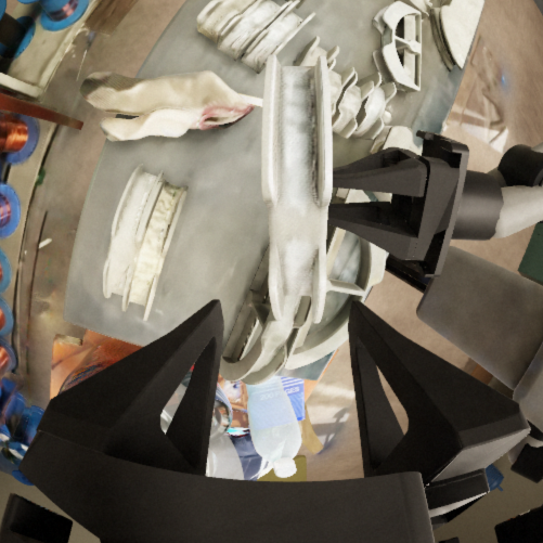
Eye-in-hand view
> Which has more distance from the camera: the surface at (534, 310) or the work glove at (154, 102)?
surface at (534, 310)
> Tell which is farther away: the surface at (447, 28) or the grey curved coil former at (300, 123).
surface at (447, 28)
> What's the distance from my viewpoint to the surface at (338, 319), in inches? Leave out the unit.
18
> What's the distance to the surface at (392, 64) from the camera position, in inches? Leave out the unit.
12
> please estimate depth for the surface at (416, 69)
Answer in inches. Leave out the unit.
13
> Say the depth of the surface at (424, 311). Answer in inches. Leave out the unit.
20
